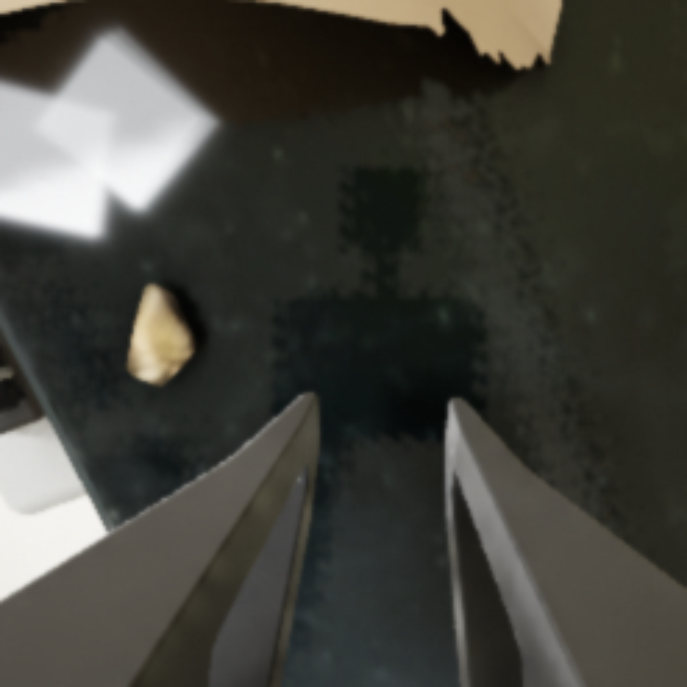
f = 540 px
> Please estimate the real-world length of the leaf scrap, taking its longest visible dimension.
24 mm.
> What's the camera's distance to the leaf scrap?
138 mm.
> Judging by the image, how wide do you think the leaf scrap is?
15 mm.
